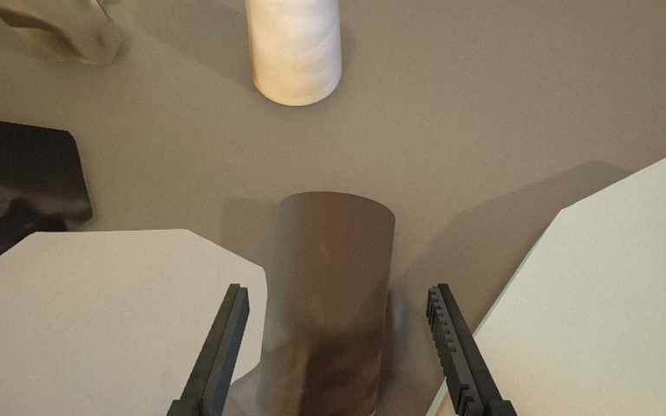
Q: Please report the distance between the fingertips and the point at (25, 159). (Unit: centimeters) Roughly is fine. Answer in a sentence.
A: The separation between the fingertips and the point at (25, 159) measures 19 cm.
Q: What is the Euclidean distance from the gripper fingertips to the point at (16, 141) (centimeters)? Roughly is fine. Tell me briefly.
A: Distance from the fingertips to the point at (16, 141): 21 cm.
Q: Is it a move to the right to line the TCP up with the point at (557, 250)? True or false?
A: True.
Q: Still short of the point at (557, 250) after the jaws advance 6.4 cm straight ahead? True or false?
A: False.
